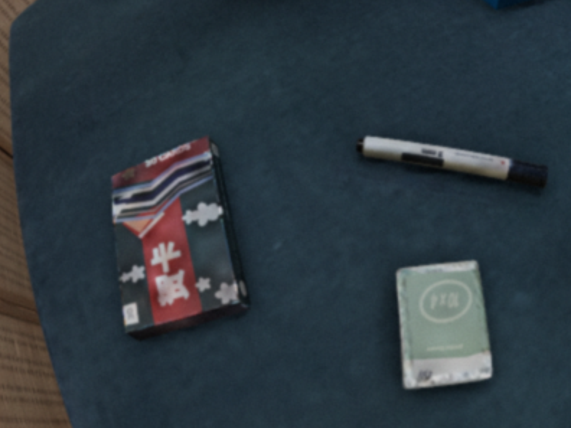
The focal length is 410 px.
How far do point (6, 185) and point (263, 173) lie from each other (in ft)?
3.055

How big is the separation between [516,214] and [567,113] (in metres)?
0.118

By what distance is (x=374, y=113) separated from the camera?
0.321 meters

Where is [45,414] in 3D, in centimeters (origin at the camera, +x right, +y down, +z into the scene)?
(-44.7, 35.8, 59.3)

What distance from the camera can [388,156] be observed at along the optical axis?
0.289 meters

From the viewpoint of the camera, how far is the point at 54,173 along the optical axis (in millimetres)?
384

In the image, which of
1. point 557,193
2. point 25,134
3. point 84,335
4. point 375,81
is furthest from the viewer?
point 25,134

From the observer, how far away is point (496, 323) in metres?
0.229

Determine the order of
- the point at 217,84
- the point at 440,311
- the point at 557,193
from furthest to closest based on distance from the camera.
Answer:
the point at 217,84 > the point at 557,193 > the point at 440,311

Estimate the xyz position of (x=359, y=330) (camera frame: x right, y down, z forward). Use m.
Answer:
(0.047, 0.074, 0.248)

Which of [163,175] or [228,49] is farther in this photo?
[228,49]

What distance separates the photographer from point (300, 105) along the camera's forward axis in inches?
13.43

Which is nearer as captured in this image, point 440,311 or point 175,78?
point 440,311

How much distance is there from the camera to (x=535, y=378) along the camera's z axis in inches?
8.14

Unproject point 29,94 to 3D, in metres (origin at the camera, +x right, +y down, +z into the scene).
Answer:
(-0.356, -0.173, 0.476)

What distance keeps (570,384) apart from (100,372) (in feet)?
1.102

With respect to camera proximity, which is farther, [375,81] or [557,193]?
[375,81]

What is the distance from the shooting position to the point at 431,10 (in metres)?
0.366

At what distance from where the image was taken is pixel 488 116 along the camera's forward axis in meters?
0.297

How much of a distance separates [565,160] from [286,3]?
1.075ft

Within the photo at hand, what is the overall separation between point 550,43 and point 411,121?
7.31 inches

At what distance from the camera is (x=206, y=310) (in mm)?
260

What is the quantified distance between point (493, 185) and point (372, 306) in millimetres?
127
